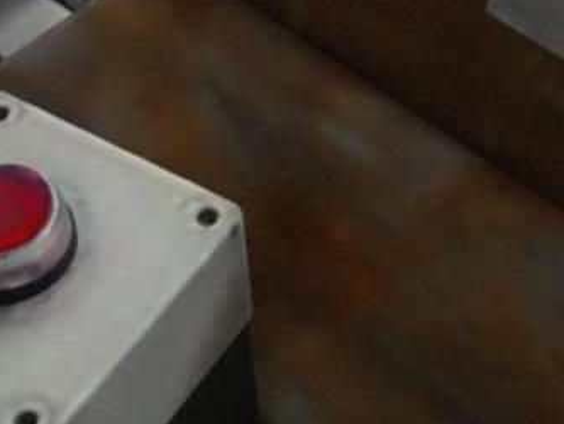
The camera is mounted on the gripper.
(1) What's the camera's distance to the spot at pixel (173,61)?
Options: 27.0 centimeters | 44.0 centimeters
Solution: 44.0 centimeters
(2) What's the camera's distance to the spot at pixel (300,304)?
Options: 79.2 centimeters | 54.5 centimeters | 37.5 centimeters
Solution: 37.5 centimeters
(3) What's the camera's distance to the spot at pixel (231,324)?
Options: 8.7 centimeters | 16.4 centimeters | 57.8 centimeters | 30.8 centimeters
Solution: 30.8 centimeters
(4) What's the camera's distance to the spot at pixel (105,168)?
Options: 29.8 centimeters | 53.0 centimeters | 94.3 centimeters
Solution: 29.8 centimeters
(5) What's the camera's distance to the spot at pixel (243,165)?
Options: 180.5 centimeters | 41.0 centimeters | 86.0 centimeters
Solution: 41.0 centimeters
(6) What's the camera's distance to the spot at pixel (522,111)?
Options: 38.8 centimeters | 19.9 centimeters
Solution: 38.8 centimeters
